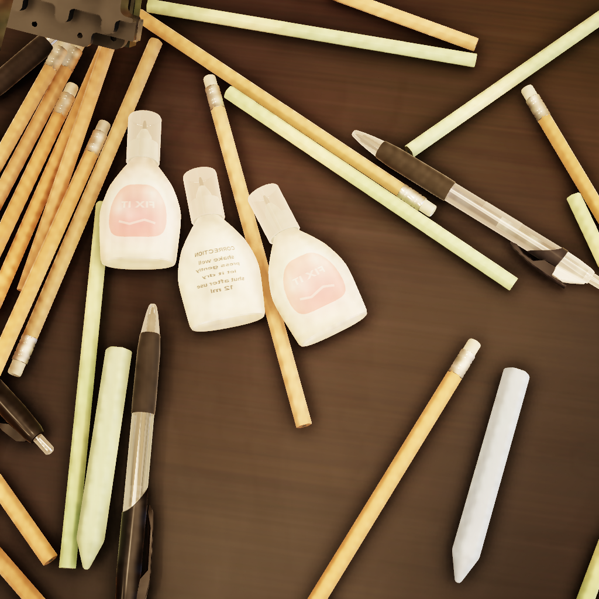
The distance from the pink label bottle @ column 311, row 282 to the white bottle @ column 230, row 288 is 37 mm.
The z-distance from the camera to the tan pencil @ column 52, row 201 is 492 mm.
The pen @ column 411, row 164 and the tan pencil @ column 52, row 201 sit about 176 mm from each other.
